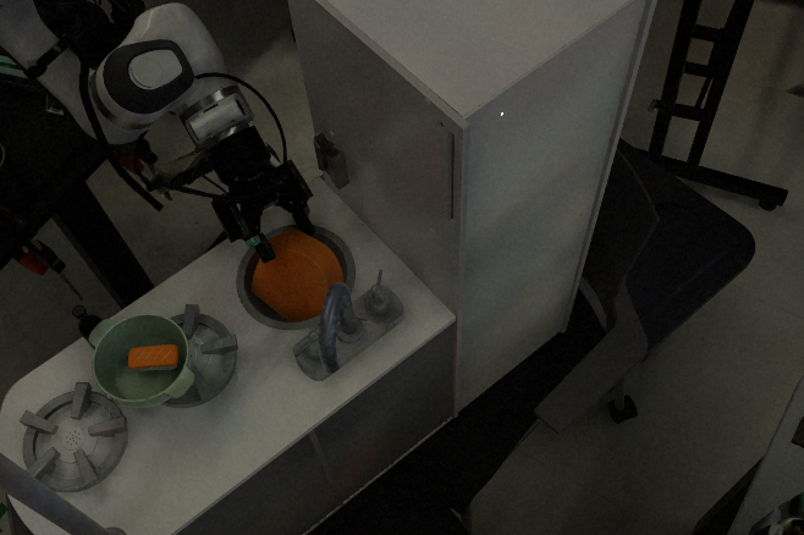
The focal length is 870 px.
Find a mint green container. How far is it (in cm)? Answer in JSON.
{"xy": [160, 387], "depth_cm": 108.5}
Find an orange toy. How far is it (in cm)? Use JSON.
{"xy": [161, 360], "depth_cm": 107.4}
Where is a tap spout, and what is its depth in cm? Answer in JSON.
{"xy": [341, 298], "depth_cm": 98.6}
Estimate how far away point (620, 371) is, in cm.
130.2
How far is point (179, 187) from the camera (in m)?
1.048
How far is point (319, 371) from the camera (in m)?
1.099
